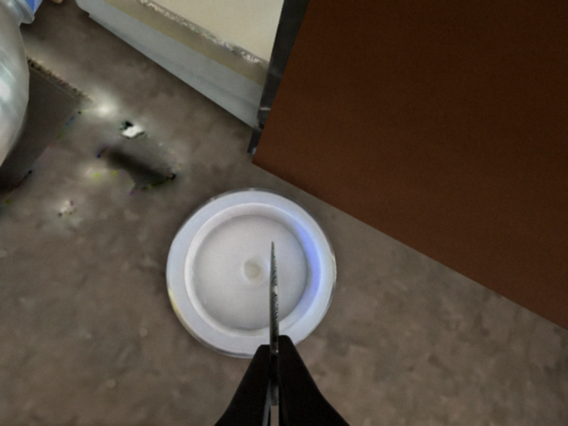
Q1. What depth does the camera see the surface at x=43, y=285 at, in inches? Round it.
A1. 6 inches.

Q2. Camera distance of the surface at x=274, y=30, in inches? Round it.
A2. 6 inches.

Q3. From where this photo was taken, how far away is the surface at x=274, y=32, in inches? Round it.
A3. 6 inches.

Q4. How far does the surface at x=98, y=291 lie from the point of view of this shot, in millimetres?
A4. 164 millimetres.

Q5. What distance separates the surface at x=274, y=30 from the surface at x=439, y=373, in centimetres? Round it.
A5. 19 centimetres.

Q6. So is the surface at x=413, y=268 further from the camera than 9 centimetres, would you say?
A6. Yes.

